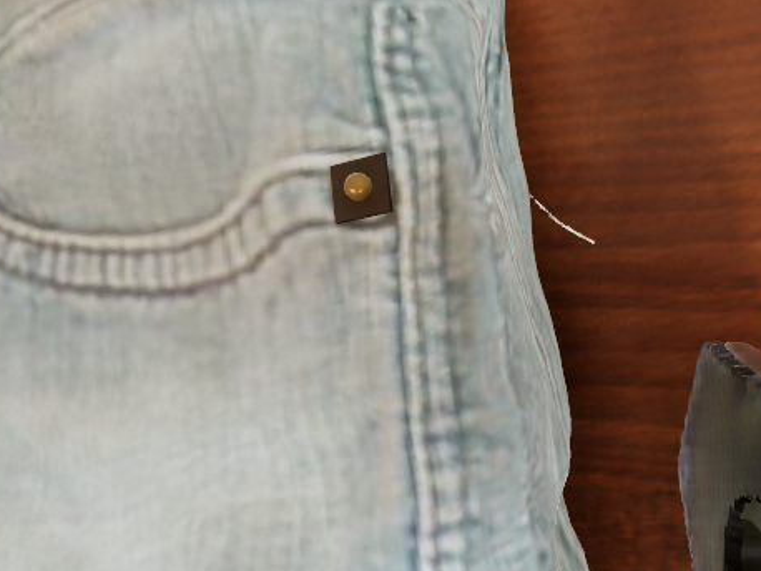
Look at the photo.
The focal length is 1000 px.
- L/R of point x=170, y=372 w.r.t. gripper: left
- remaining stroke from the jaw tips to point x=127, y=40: 99 mm
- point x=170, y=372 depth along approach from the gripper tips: 57 mm
